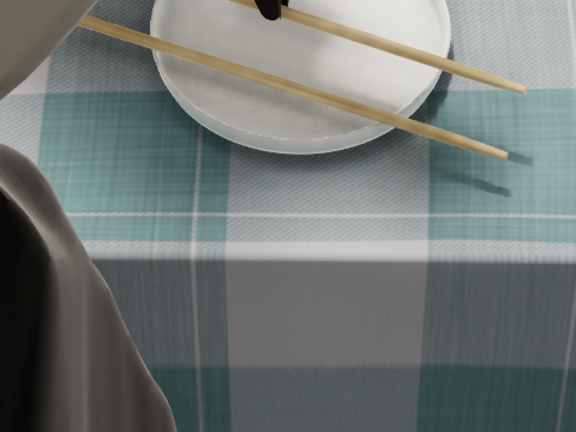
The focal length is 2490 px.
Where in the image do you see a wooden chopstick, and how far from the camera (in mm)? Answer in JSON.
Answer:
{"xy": [288, 16], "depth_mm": 991}

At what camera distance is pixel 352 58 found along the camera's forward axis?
1.01m

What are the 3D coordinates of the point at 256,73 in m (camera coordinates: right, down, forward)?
(-0.013, -0.057, 0.989)

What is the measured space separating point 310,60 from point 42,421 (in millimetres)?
459

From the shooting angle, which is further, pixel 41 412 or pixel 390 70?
pixel 390 70

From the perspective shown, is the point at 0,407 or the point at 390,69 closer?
the point at 0,407

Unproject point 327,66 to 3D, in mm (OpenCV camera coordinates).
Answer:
(16, -61, 1010)

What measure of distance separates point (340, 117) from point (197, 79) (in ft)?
0.20

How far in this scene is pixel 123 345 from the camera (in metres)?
0.70

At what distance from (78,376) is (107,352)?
0.186 ft

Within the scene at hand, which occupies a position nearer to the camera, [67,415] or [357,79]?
[67,415]

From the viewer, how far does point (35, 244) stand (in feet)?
1.95

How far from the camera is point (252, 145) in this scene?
38.70 inches

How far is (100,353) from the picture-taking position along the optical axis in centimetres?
67.3

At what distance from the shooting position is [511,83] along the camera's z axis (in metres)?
0.97

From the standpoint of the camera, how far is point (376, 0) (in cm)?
103.2

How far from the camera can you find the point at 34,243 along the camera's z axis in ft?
1.95

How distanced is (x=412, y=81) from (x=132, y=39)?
0.374ft
